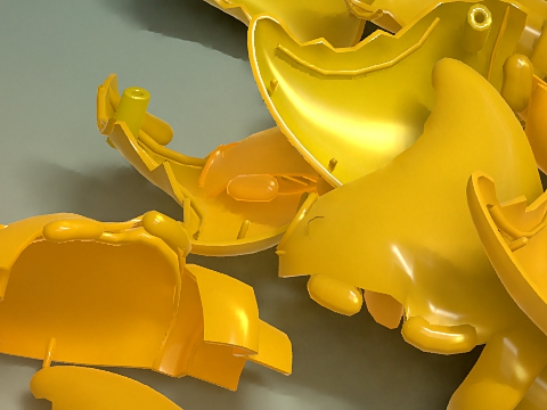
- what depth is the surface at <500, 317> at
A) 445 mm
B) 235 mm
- A) 445 mm
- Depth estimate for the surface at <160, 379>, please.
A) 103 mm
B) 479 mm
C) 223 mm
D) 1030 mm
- B) 479 mm
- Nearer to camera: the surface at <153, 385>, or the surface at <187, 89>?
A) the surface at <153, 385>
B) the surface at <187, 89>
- A) the surface at <153, 385>
